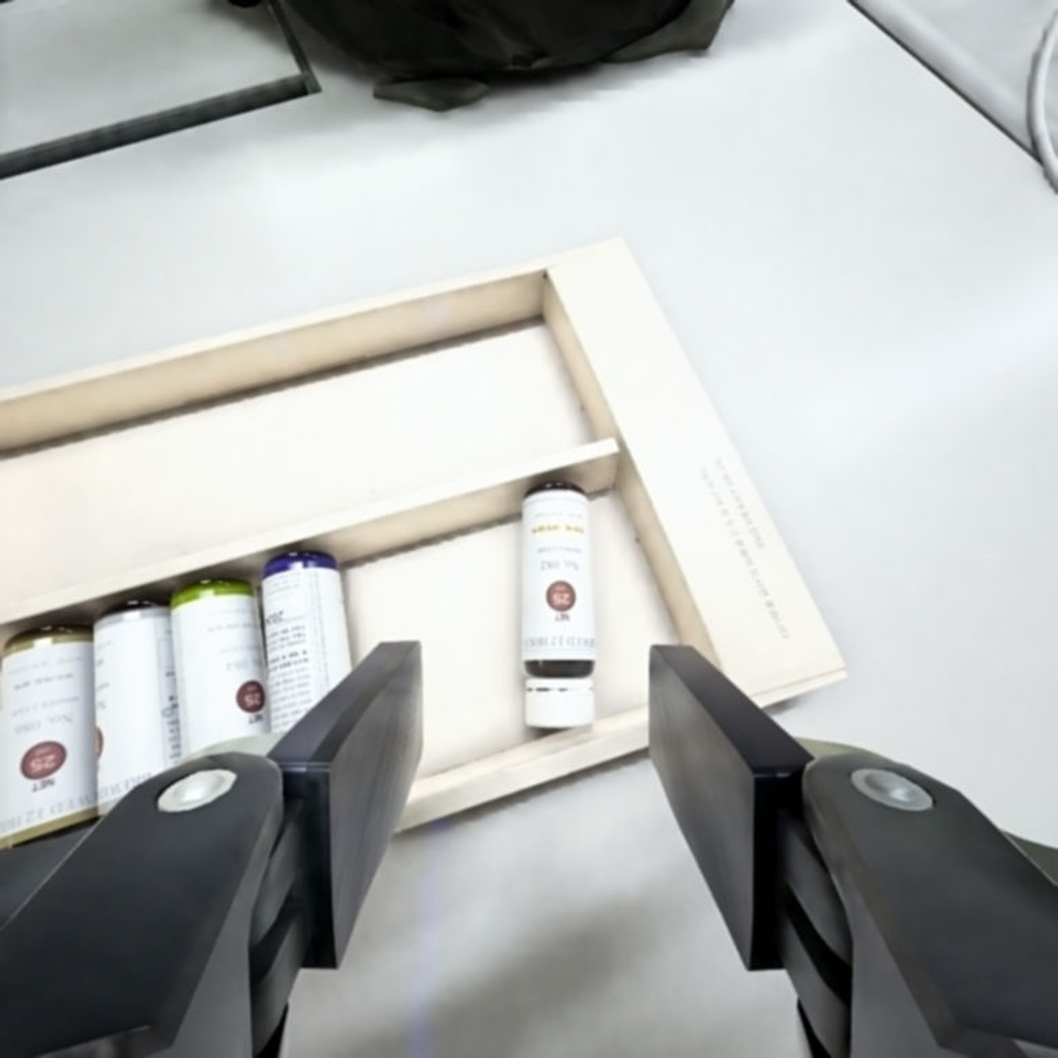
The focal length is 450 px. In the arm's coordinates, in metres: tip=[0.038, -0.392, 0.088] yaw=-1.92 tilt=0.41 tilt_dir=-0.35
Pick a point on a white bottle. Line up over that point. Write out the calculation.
White bottle: pixel (548, 588)
Where the gripper would land: (534, 688)
Offset right in the image ≈ 0.004 m
Offset up in the image ≈ 0.030 m
Image right, in the arm's axes = (cos(yaw), sin(yaw)) = (cos(-1.92), sin(-1.92)) = (-0.342, -0.940)
Image up, in the arm's axes = (-sin(yaw), cos(yaw)) = (0.940, -0.342)
Move = offset right · image right + offset up · image up = 0.004 · (-0.342, -0.940) + 0.030 · (0.940, -0.342) = (0.027, -0.014) m
New position = tip + move = (0.038, -0.392) + (0.027, -0.014) = (0.065, -0.406) m
Length of the move = √(0.027² + (-0.014)²) = 0.030 m
Lined up before the move (within 0.02 m)? 0.030 ≥ 0.02, so no
